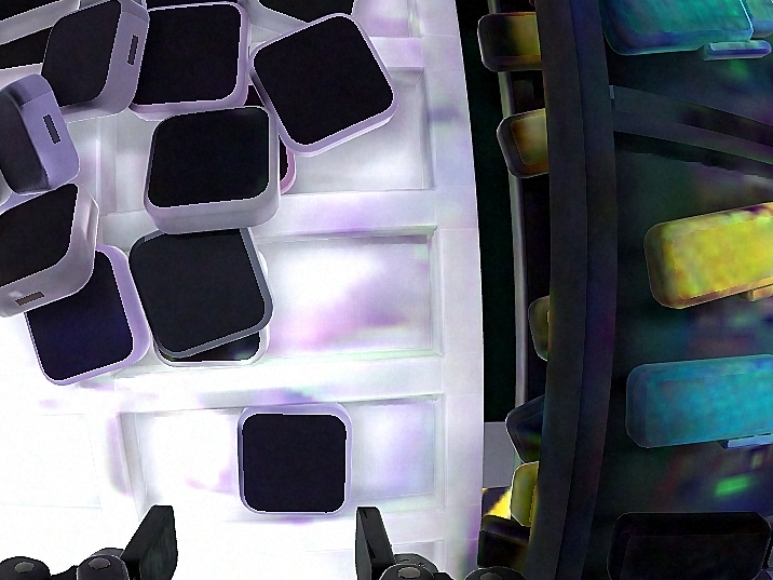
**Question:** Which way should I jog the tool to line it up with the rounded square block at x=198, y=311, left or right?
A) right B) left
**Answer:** B

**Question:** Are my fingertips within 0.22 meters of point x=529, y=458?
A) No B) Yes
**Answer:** B

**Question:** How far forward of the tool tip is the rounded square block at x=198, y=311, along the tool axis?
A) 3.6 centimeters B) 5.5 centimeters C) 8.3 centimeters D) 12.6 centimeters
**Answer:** A

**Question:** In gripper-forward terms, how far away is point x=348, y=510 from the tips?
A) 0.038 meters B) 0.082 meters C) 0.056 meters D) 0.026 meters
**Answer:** C

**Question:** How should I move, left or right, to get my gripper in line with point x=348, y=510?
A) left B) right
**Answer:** B

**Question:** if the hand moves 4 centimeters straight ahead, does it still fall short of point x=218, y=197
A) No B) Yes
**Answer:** A

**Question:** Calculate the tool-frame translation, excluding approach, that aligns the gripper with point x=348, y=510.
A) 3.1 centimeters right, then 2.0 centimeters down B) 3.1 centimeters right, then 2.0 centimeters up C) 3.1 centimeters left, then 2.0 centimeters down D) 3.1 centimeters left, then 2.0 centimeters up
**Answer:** A

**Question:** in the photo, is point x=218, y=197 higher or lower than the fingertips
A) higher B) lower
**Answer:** A

